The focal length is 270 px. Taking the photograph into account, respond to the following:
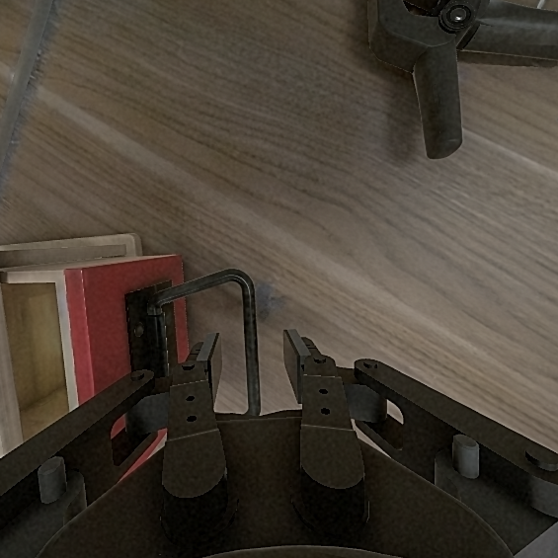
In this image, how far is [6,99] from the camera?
0.638ft

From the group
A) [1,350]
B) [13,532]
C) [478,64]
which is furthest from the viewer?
[478,64]

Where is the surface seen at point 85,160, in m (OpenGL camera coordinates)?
(-0.164, 0.101, -0.196)

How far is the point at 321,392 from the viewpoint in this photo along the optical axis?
8.5cm

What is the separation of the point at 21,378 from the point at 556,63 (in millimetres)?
390

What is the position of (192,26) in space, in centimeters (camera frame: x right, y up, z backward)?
(-6.4, 18.3, -16.9)

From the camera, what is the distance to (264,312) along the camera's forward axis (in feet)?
0.655

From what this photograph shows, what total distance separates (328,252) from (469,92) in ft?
0.400

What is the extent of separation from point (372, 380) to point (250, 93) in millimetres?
188

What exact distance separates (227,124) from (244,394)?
0.668 feet

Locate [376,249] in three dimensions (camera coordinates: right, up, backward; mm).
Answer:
(61, 22, -183)

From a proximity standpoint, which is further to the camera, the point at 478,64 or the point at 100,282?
the point at 478,64

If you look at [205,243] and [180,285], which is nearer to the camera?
[180,285]

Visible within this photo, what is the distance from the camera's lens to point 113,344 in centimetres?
12.2

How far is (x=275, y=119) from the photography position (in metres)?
0.174

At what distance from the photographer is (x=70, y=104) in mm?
189

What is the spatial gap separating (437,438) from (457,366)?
0.128m

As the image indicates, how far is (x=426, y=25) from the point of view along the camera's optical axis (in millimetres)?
135

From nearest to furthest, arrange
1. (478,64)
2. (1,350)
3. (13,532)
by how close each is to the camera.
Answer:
(13,532) → (1,350) → (478,64)

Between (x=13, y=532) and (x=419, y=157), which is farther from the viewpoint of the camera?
(x=419, y=157)

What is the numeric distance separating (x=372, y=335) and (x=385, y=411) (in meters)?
0.088

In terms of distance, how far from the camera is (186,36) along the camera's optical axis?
170mm

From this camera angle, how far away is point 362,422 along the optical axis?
109 millimetres
